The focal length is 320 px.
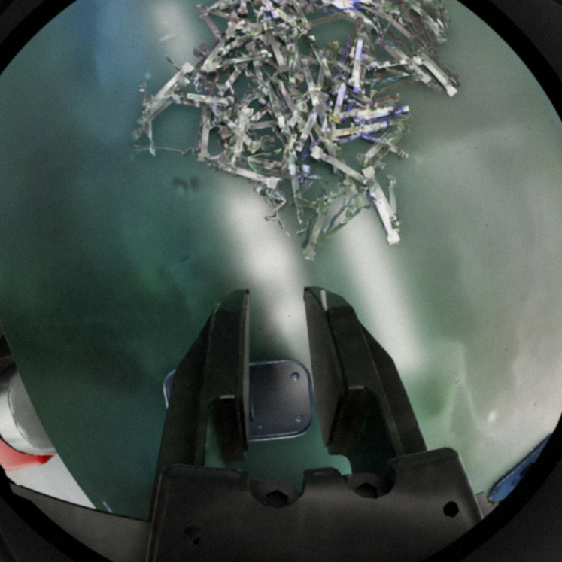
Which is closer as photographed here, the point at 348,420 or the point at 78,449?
the point at 348,420

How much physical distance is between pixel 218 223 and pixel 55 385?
5.06 inches

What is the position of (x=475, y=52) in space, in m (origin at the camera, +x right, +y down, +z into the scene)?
(0.125, -0.140, 0.140)

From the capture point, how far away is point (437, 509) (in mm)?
25

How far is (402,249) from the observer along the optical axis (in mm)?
144

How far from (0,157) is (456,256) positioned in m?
0.266

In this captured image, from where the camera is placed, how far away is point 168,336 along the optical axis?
5.59 inches

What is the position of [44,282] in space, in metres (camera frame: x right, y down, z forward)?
(-0.125, 0.003, 0.137)

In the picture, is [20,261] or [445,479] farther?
[20,261]

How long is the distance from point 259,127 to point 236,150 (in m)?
0.016

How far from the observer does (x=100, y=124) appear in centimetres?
13.4

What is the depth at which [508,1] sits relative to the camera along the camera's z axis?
0.8 centimetres

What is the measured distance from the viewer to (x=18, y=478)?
89.0cm

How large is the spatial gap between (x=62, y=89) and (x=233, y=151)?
116 mm

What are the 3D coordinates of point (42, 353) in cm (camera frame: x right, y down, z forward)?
(-13.0, 4.2, 14.0)

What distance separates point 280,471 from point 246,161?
15.4 cm

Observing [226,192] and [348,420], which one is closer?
[348,420]

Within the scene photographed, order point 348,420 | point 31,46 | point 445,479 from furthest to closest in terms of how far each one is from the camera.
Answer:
point 31,46 → point 348,420 → point 445,479

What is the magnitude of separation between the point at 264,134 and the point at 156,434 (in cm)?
15.8

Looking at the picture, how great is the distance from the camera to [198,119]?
0.447ft

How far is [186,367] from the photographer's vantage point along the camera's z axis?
0.070m

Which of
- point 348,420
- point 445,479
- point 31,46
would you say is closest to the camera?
point 445,479

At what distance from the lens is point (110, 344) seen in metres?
0.141
